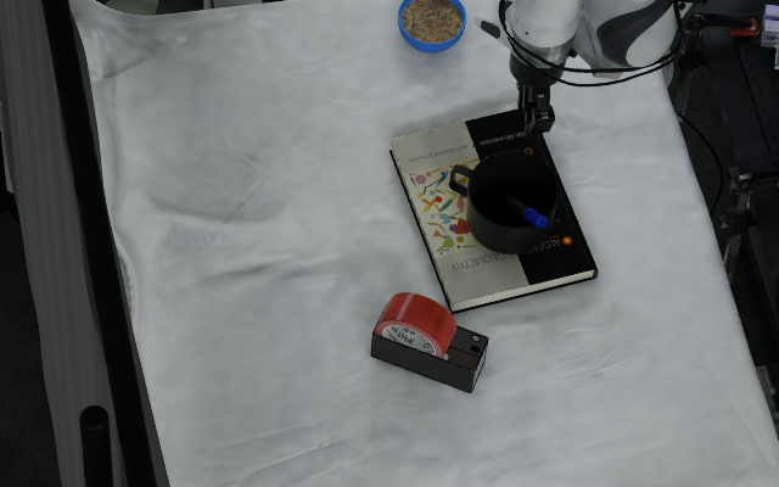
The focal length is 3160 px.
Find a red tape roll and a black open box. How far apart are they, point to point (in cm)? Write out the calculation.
Red tape roll: pixel (427, 324), depth ≈ 419.9 cm
Black open box: pixel (453, 370), depth ≈ 424.1 cm
Gap in the image plane ≈ 7.2 cm
Depth gap = 424.1 - 419.9 = 4.2 cm
Total distance = √(gap in the image plane² + depth gap²) = √(7.2² + 4.2²) = 8.3 cm
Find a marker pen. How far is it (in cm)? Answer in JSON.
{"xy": [516, 206], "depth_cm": 431.3}
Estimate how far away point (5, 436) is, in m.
5.021
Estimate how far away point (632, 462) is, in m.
4.230
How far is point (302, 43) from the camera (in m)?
4.561
